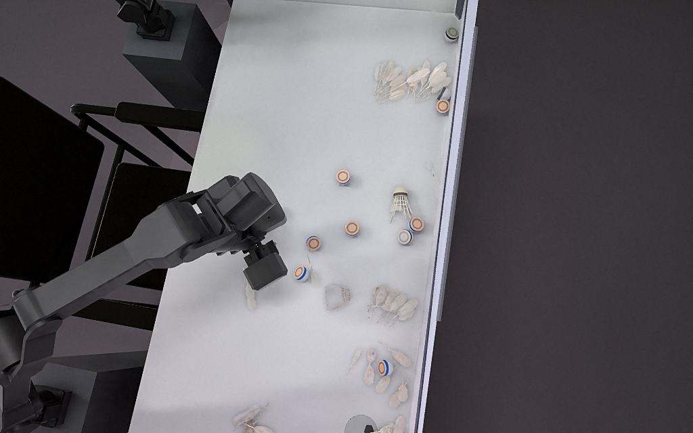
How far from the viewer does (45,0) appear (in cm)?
205.8

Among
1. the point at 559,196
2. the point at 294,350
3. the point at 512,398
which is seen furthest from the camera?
the point at 559,196

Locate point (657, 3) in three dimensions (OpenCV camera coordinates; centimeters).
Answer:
(113.1, -77.4, 178.4)

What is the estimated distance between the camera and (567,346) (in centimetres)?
154.8

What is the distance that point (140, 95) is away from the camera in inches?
75.13

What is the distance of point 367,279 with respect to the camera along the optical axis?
2.999 feet

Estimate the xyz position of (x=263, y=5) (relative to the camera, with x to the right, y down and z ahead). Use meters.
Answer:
(-0.181, -0.462, 1.071)

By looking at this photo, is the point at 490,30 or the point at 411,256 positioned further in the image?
the point at 490,30

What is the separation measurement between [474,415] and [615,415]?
1.383 ft

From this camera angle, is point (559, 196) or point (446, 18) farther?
point (559, 196)

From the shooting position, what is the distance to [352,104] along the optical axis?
39.34 inches

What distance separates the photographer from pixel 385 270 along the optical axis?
2.999 ft

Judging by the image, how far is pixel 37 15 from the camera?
6.704 feet

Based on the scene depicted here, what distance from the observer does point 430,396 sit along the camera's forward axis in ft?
5.098

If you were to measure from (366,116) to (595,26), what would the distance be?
1.276m

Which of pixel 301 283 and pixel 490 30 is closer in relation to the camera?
pixel 301 283

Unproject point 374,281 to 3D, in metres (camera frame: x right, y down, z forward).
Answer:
(0.052, 0.121, 0.911)

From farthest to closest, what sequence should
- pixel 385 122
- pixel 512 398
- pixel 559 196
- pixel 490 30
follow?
pixel 490 30
pixel 559 196
pixel 512 398
pixel 385 122

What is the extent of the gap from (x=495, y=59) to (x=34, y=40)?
184.8 cm

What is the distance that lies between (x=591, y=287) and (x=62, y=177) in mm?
1552

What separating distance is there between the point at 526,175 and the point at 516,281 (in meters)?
0.369

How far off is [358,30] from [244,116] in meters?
0.300

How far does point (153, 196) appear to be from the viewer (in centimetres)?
130.5
